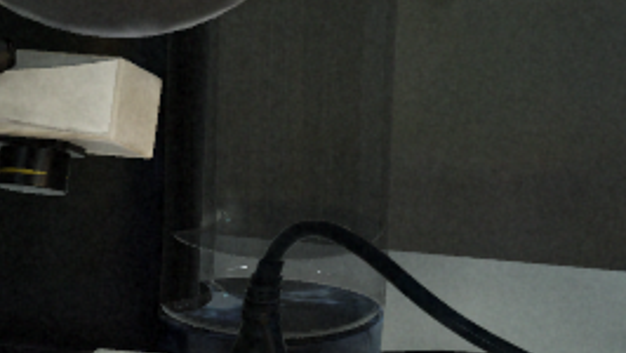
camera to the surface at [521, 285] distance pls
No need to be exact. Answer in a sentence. That's 1.9 m.
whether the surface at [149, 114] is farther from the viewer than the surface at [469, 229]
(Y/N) N.
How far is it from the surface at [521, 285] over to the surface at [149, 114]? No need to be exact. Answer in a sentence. I'd say 0.8 m.
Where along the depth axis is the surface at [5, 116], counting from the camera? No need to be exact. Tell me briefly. About 1.0 m from the camera.
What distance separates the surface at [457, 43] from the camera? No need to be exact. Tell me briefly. Depth: 2.5 m.
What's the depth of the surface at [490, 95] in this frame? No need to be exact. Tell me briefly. About 2.5 m.
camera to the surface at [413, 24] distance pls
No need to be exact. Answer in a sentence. The camera is 2.5 m from the surface at [413, 24].
